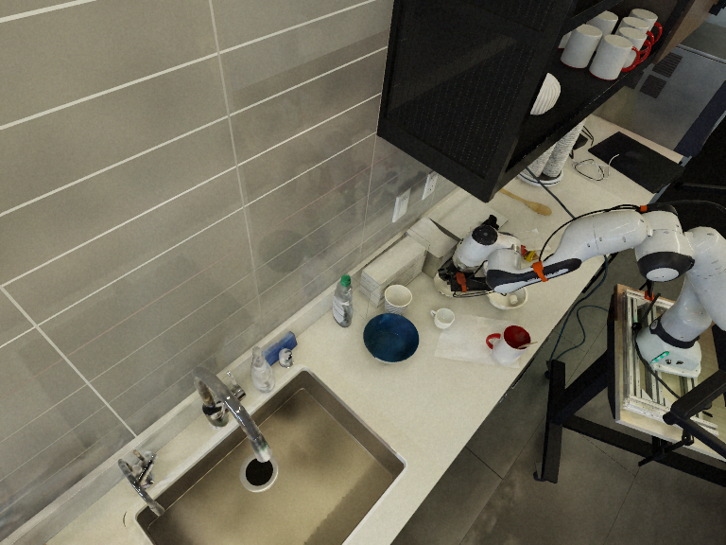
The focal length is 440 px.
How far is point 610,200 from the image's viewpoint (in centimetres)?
200.4

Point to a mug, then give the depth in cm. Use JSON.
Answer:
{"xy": [603, 64], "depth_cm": 128.3}

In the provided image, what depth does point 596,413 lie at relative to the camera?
2280mm

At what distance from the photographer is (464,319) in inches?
59.91

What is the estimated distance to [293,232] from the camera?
108.4cm

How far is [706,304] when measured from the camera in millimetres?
1256

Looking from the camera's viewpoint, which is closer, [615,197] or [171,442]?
[171,442]

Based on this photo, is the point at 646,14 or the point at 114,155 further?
the point at 646,14

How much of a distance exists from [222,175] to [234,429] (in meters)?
0.759

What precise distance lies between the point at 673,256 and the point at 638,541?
5.015 feet

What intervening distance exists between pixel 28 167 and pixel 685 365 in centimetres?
181.8

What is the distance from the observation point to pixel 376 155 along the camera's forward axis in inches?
46.02

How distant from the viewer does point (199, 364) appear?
111.5 cm

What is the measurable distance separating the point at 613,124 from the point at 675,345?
1473 millimetres

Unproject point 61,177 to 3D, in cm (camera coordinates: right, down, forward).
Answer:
(-39.8, -12.6, 58.8)

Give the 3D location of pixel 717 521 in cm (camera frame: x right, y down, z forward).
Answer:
(160.3, 112.5, 200.9)

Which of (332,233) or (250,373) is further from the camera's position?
(250,373)

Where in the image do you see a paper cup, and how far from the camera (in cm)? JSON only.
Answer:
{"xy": [396, 295], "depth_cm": 147.7}

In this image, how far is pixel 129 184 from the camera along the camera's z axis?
0.669 m
